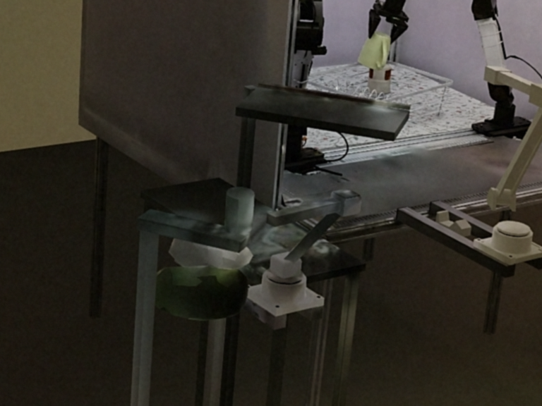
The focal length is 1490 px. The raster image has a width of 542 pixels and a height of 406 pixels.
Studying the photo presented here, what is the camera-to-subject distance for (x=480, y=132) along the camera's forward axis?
4.471m

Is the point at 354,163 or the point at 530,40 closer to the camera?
the point at 354,163

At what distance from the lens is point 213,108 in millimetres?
3928

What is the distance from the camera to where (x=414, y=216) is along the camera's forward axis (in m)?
3.692

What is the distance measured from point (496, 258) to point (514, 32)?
1.453 m

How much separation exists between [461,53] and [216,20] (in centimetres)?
135.2

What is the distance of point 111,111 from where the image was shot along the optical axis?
173.52 inches

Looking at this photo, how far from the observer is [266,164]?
3.753m

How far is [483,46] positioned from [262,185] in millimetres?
1016

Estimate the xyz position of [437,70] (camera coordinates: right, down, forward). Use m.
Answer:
(0.567, -0.454, 5.073)

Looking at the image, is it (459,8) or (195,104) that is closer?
(195,104)

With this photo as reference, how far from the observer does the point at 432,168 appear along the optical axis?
4.130 meters

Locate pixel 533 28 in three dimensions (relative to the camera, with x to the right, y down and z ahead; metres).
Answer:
(0.825, -0.550, 4.666)

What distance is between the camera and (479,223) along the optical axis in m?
3.683

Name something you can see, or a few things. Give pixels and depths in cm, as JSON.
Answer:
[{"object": "light green mug", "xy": [372, 57], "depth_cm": 451.3}, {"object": "white wire dish rack", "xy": [397, 96], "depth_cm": 435.3}]

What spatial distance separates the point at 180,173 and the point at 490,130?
38.27 inches

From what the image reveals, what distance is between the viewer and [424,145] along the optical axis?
430.1 centimetres
